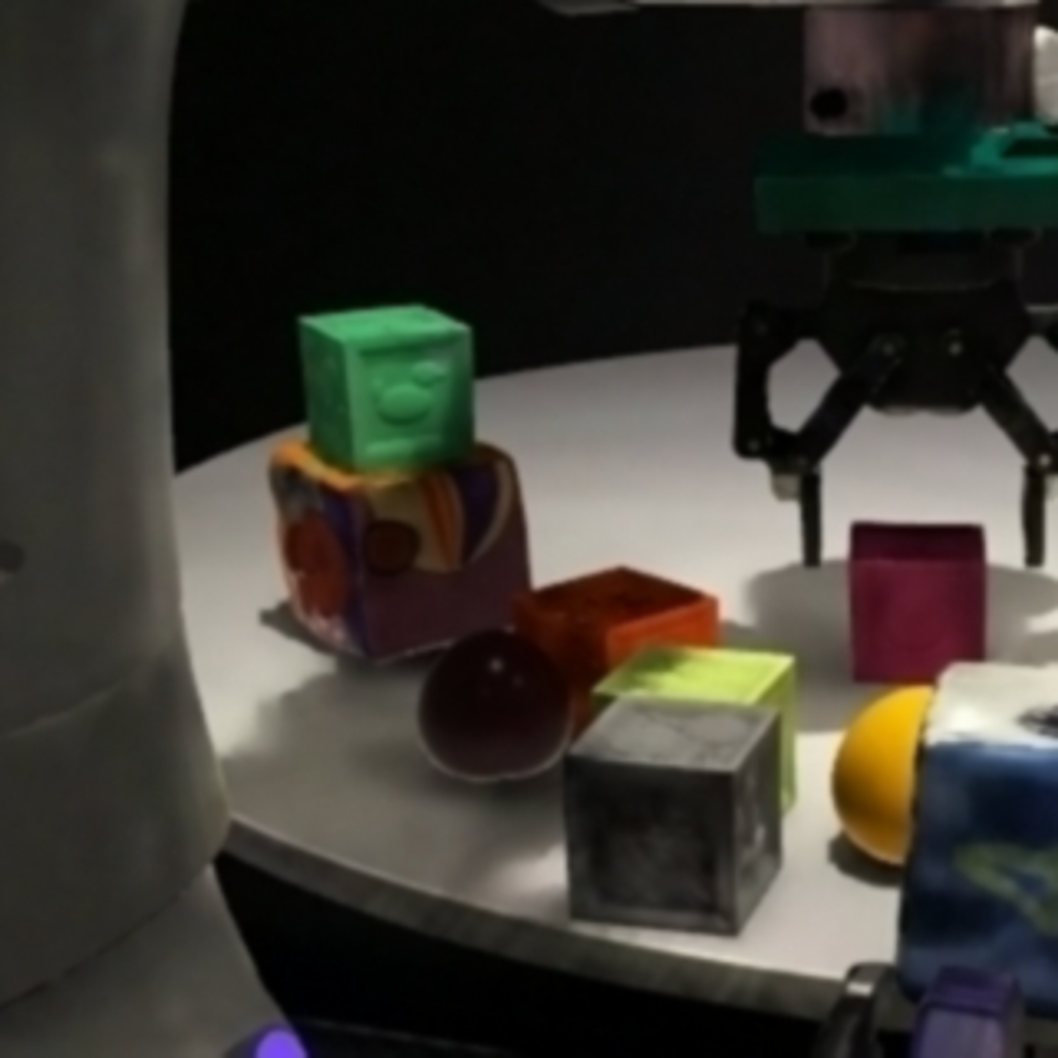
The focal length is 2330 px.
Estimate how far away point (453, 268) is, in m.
1.913
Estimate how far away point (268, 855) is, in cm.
77.6
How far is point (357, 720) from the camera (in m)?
0.879
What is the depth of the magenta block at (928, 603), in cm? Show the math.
True size ≈ 5.2 cm
Opposite edges: (851, 603), (984, 603)
Size in the image = 984 - 851 = 133 px
Distance = focal length · true size / size in the image = 2330 · 5.2 / 133 = 91.1 cm
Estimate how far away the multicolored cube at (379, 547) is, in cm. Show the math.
True size ≈ 10.3 cm
Opposite edges: (280, 558), (527, 533)
Size in the image = √((527 - 280)² + (558 - 533)²) = 248 px
Distance = focal length · true size / size in the image = 2330 · 10.3 / 248 = 96.8 cm
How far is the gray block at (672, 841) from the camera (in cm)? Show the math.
True size ≈ 7.5 cm
Opposite edges: (672, 699), (672, 929)
Size in the image = 929 - 699 = 230 px
Distance = focal length · true size / size in the image = 2330 · 7.5 / 230 = 76.0 cm
